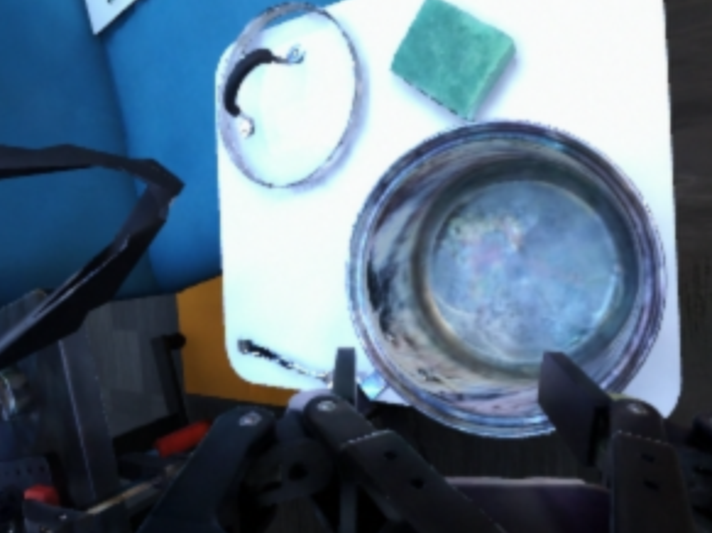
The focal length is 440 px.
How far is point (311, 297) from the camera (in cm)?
42.9
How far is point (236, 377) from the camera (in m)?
1.376
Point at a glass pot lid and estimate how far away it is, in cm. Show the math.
Pixel: (280, 143)
Edges: (289, 3), (289, 188)
Size in the image = 188 - 3 = 185 px
Actual size ≈ 16.5 cm
Distance from the camera = focal length * actual size / size in the image = 440 * 16.5 / 185 = 39.2 cm
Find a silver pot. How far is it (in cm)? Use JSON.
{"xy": [512, 262], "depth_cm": 32.8}
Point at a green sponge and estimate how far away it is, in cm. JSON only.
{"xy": [431, 64], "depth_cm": 33.5}
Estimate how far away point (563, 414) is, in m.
0.142
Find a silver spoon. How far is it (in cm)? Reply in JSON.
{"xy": [255, 348], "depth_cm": 46.6}
